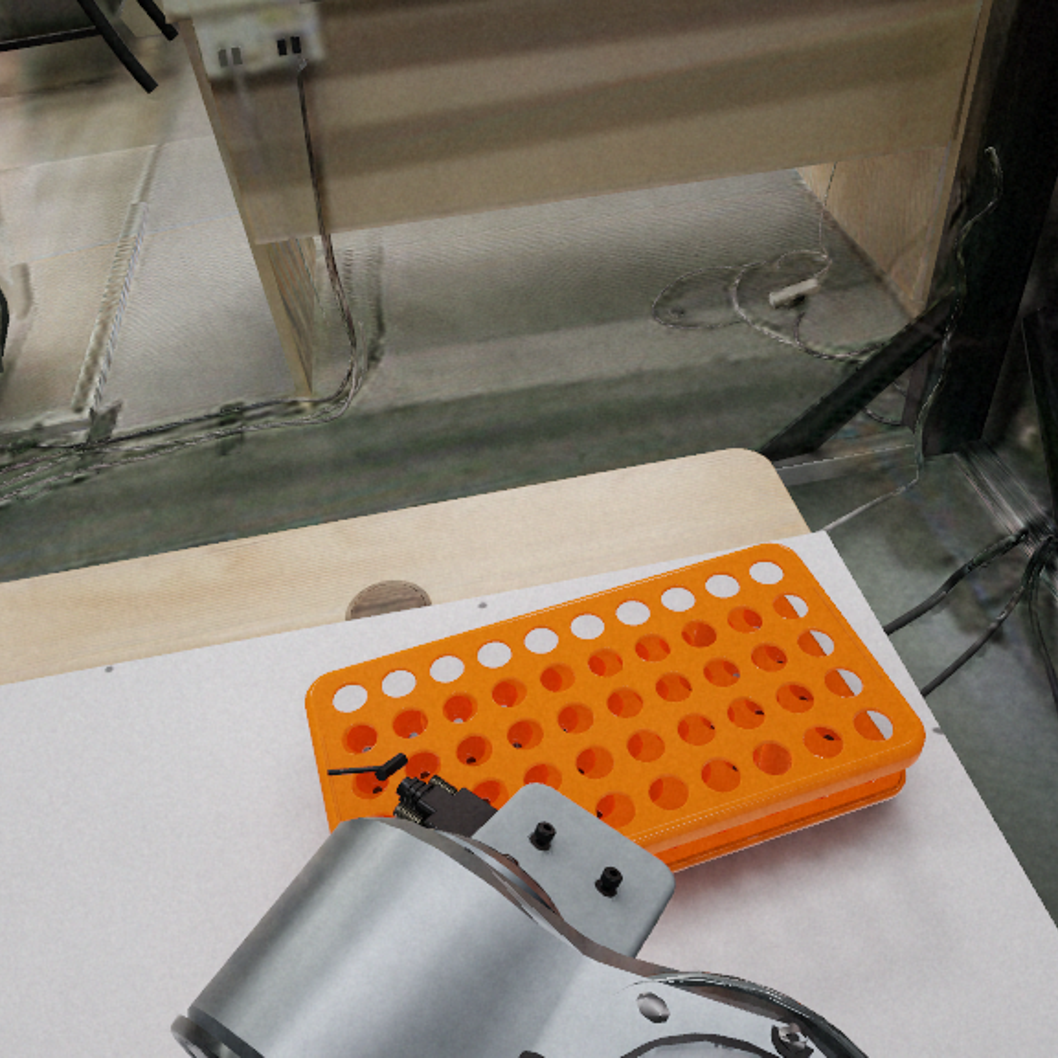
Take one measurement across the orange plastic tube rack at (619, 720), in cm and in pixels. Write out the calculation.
Real span ≈ 23.7 cm
Edge pixels: (328, 823), (876, 661)
Span in the image = √((876 - 328)² + (823 - 661)²) = 571 px
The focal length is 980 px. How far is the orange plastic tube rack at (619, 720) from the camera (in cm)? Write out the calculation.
Distance from the camera = focal length · real span / span in the image = 980 · 23.7 / 571 = 40.7 cm
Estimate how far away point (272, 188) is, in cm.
150.3
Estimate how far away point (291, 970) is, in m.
0.137
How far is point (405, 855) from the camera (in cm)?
14.7
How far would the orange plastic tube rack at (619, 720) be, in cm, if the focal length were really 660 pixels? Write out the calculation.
Distance from the camera = focal length · real span / span in the image = 660 · 23.7 / 571 = 27.4 cm
